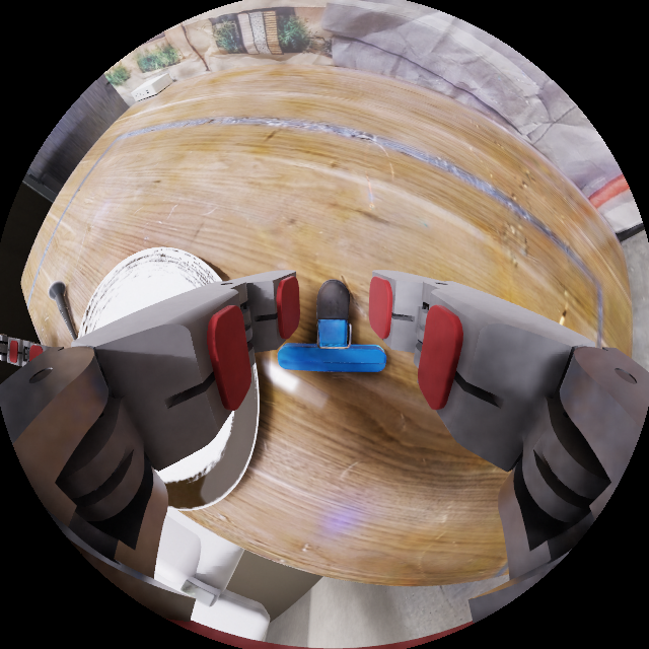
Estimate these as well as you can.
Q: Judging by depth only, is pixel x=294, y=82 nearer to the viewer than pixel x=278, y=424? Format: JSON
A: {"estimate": false}
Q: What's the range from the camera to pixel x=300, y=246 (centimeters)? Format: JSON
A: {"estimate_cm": 18.7}
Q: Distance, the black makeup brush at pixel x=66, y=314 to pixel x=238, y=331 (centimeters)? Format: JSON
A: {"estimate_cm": 35.5}
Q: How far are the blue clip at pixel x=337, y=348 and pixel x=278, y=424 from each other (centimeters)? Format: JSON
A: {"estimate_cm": 7.7}
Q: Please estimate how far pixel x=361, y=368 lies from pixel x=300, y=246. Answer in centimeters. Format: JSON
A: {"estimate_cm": 11.1}
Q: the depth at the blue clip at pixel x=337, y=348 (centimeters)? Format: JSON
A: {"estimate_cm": 15.7}
